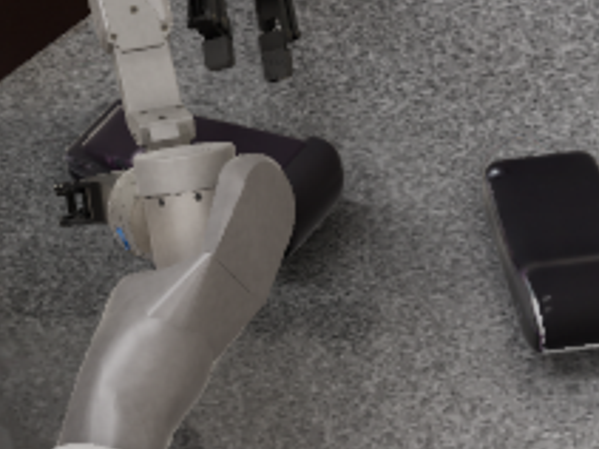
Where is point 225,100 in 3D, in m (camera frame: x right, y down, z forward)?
(-0.047, -0.079, 3.316)

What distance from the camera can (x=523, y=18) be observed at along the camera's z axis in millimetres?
3378

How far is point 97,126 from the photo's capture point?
3.265m

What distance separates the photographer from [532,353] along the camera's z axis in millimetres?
3165

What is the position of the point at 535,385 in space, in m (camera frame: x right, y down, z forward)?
(0.143, 0.097, 3.146)

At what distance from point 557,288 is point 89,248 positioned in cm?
30.2

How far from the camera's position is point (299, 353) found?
316.0cm

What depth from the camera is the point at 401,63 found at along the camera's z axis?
3344 millimetres

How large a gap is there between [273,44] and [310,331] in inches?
7.54

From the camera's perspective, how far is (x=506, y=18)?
3.377 metres

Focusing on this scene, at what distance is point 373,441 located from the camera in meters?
3.110

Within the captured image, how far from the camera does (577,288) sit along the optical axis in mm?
3126

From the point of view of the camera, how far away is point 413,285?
3.203 meters

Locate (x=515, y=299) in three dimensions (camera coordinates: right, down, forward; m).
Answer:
(0.132, 0.046, 3.179)
